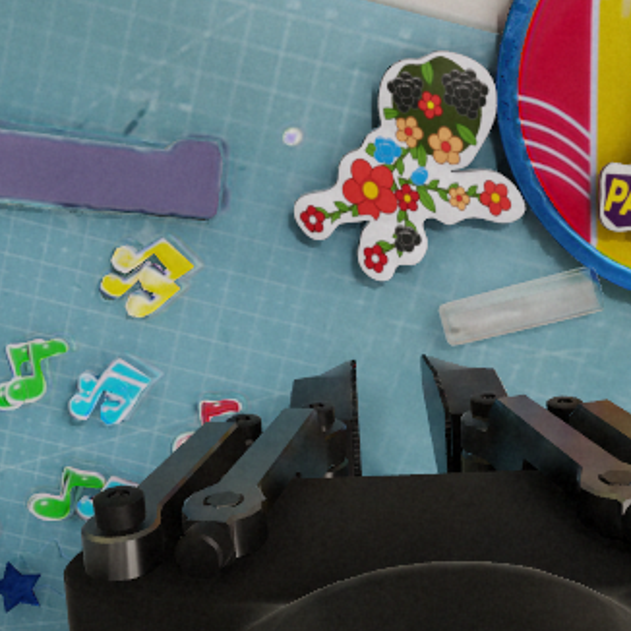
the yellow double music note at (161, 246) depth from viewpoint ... 0.26 m.
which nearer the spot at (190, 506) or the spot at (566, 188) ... The spot at (190, 506).
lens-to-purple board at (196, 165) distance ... 0.26 m.
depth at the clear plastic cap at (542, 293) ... 0.25 m.
